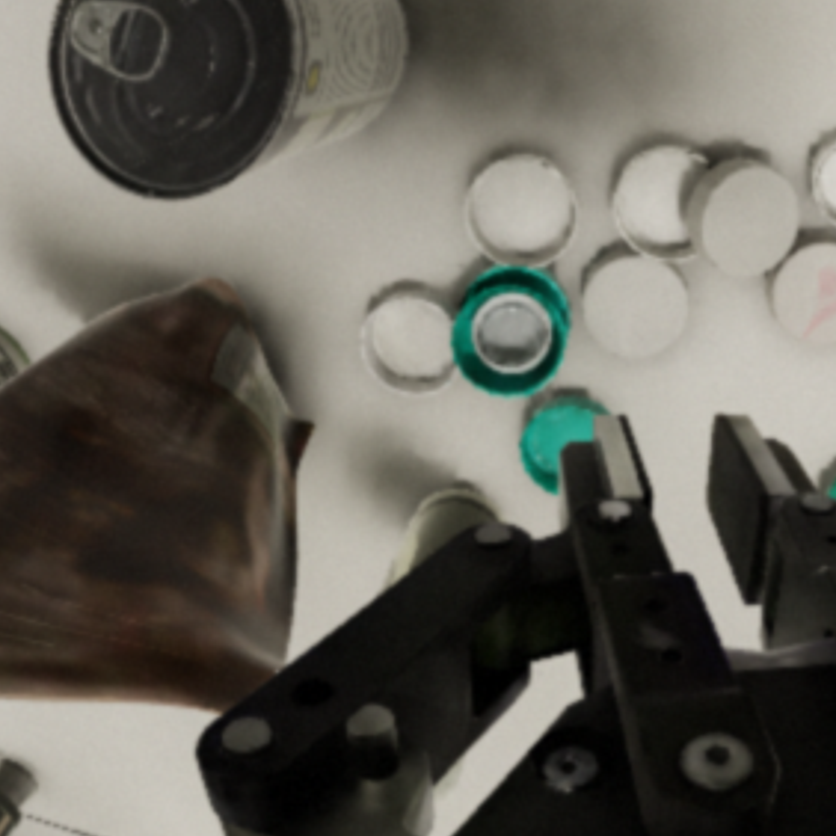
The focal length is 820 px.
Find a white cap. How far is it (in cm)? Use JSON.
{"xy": [532, 209], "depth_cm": 29.1}
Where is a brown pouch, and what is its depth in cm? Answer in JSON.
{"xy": [111, 449], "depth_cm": 24.7}
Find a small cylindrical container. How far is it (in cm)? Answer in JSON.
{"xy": [7, 798], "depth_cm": 47.8}
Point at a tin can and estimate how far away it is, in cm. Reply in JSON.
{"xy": [137, 69], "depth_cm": 18.7}
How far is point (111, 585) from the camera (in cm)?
19.6
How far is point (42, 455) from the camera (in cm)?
22.7
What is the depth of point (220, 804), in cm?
7.4
